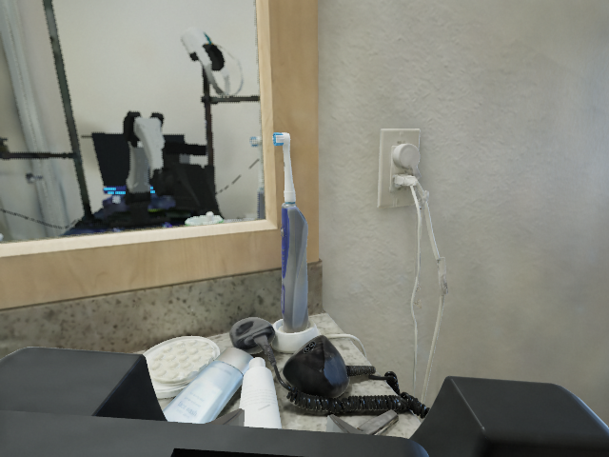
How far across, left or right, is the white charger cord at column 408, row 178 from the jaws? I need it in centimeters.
15.3 cm right
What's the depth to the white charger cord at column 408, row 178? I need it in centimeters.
approx. 43.3 cm
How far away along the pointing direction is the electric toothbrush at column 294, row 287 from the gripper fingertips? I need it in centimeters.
approx. 20.9 cm
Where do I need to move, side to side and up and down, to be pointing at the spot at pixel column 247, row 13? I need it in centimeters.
5.6 cm left / 24.5 cm up
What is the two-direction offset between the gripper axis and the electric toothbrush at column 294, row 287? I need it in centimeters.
0.4 cm left / 4.9 cm down
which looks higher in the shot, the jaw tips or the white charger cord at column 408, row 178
the white charger cord at column 408, row 178
